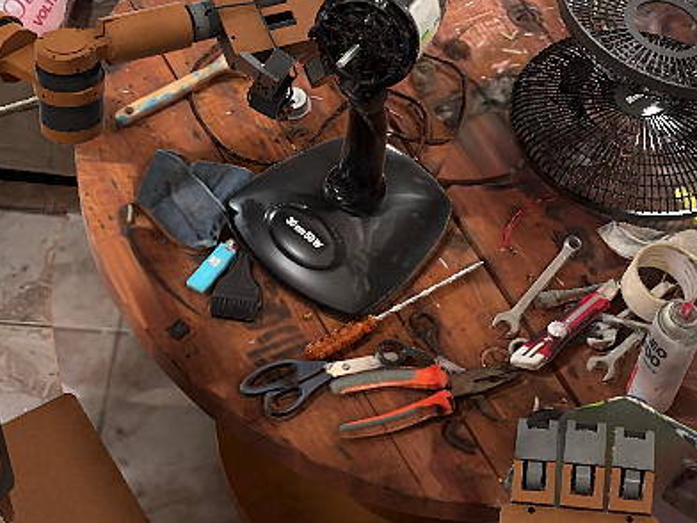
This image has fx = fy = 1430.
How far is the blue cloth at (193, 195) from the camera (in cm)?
171.3
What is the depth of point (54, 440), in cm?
193.6
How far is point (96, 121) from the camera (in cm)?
149.8
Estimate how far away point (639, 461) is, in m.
1.081
